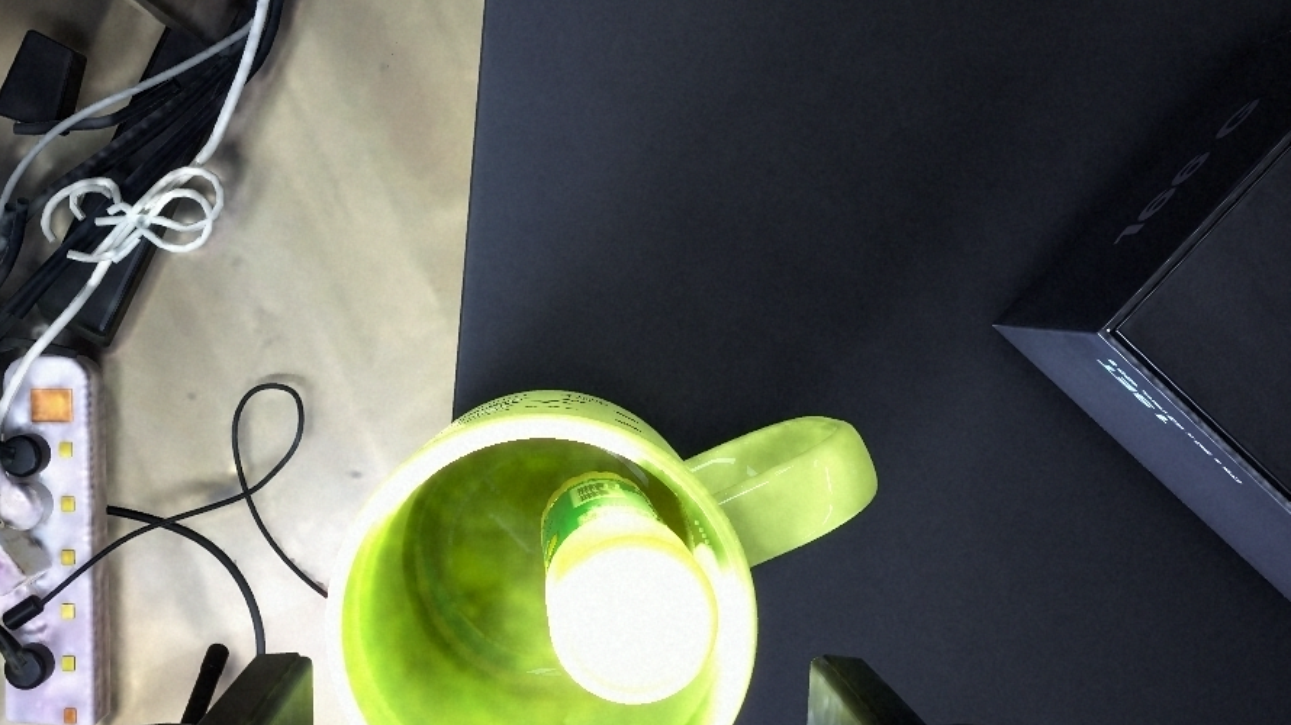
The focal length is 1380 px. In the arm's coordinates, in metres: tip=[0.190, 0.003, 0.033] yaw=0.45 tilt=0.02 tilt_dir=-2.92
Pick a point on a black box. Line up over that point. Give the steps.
Black box: pixel (1194, 464)
Where the gripper would land: (563, 609)
Gap right in the picture ≈ 0.145 m
Gap up in the picture ≈ 0.018 m
Picture right, in the arm's axes = (cos(yaw), sin(yaw)) = (cos(0.45), sin(0.45)) = (0.900, 0.435)
Picture up, in the arm's axes = (-sin(yaw), cos(yaw)) = (-0.435, 0.900)
Move = gap right × picture right + gap up × picture up = 0.145 × (0.900, 0.435) + 0.018 × (-0.435, 0.900) = (0.123, 0.079) m
New position = tip + move = (0.190, 0.003) + (0.123, 0.079) = (0.313, 0.082) m
Distance to move = √(0.123² + 0.079²) = 0.146 m
Lined up before the move (within 0.02 m)? 0.146 ≥ 0.02, so no
